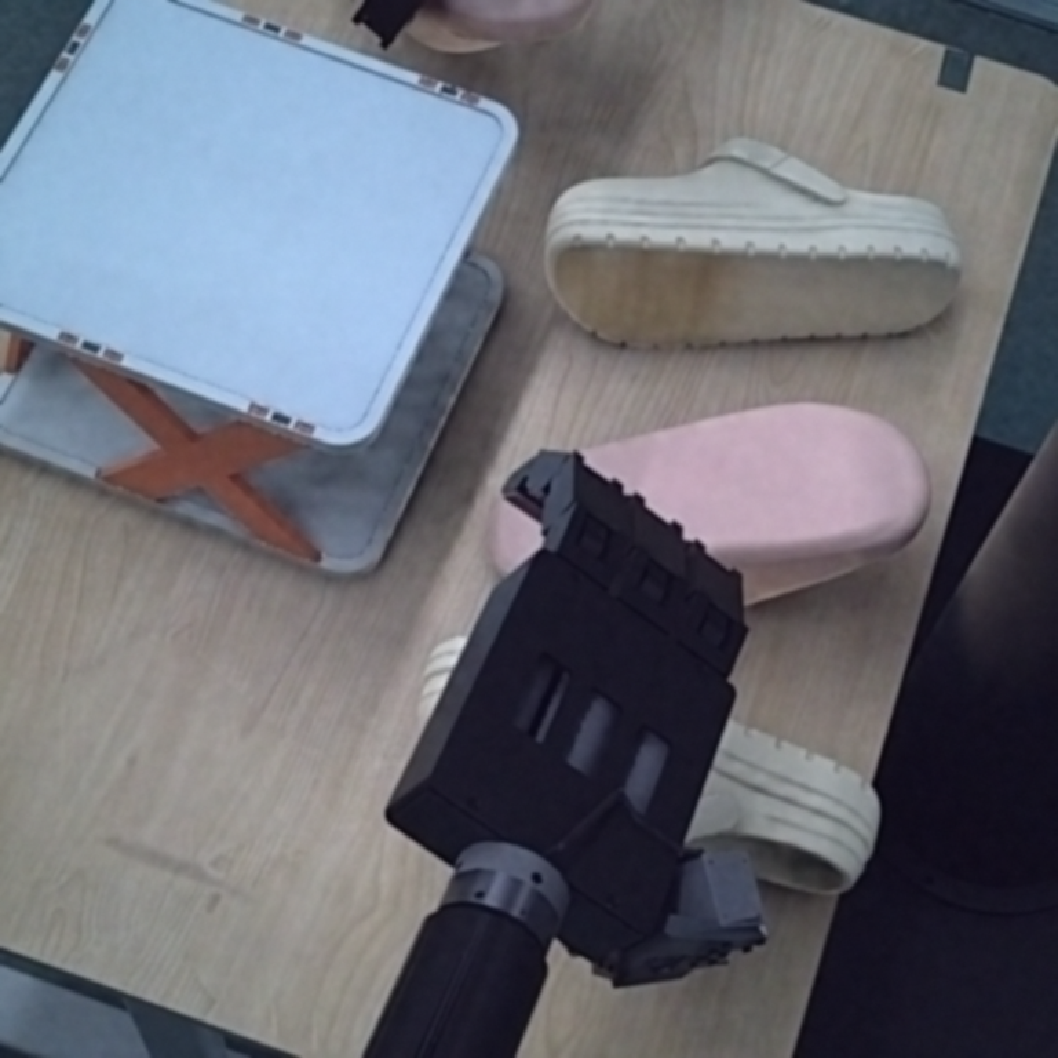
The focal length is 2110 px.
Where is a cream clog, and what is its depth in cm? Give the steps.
Pixel: (644, 284)
Opposite edges: (545, 252), (951, 227)
Size in pixels = sqrt((951 - 545)**2 + (252 - 227)**2) = 407 px
True size ~ 25.4 cm
Distance = focal length * true size / size in pixels = 2110 * 25.4 / 407 = 131.7 cm
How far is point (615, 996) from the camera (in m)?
1.165
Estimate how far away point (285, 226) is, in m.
1.168
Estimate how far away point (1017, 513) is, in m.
1.144
